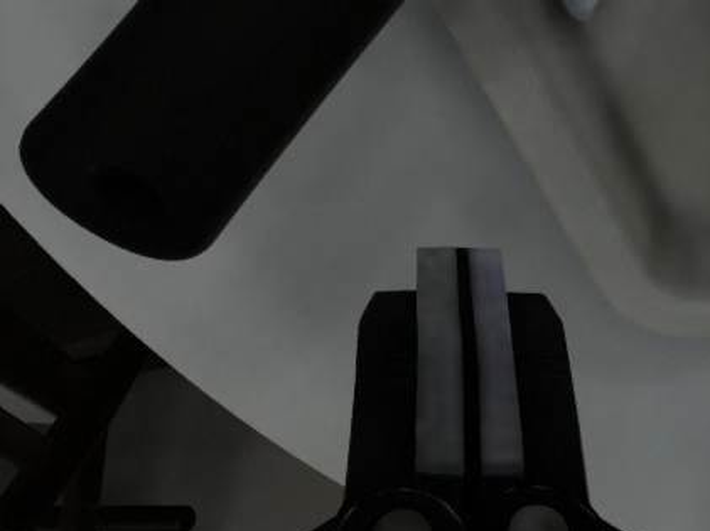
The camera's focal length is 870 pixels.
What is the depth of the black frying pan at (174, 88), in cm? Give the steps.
Real size ≈ 2.8 cm
Edges: (122, 18), (285, 148)
Size in pixels = √((285 - 122)² + (148 - 18)²) = 208 px
Depth = focal length × real size / size in pixels = 870 × 2.8 / 208 = 11.7 cm
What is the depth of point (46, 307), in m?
1.338
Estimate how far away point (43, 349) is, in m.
0.864
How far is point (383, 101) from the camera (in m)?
0.228
